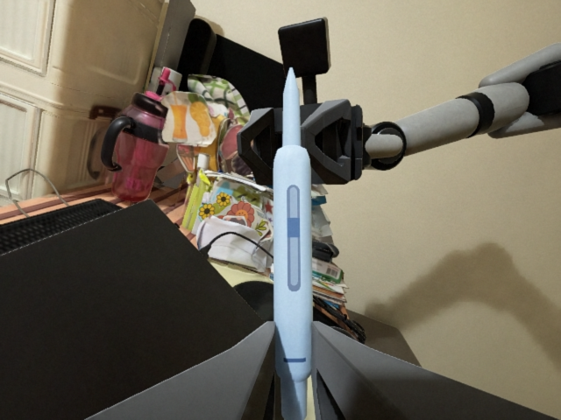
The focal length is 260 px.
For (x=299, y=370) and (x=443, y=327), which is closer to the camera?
(x=299, y=370)

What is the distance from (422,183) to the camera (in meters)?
0.77

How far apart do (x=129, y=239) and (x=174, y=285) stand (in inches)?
1.86

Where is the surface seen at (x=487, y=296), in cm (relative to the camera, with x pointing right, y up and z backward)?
(69.6, -29.0, -86.9)

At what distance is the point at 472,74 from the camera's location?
69.5 cm

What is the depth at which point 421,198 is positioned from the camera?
784 millimetres

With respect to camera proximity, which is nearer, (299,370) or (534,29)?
(299,370)

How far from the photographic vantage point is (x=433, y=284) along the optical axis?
0.86 meters

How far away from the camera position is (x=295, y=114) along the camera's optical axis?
0.272ft

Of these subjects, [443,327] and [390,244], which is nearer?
[390,244]

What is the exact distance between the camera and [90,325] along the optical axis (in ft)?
0.42

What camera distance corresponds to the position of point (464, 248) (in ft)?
2.71

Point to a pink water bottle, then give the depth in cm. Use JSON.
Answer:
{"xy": [132, 123], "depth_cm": 43.8}

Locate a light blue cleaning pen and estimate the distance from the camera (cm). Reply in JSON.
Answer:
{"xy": [287, 309], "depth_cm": 7.6}

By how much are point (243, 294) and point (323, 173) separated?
254 millimetres

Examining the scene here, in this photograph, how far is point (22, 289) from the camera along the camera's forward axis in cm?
11.4

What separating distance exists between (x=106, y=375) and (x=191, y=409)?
0.430 feet

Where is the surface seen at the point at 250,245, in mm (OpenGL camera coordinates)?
(-49, -57, -417)

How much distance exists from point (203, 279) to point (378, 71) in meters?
0.72
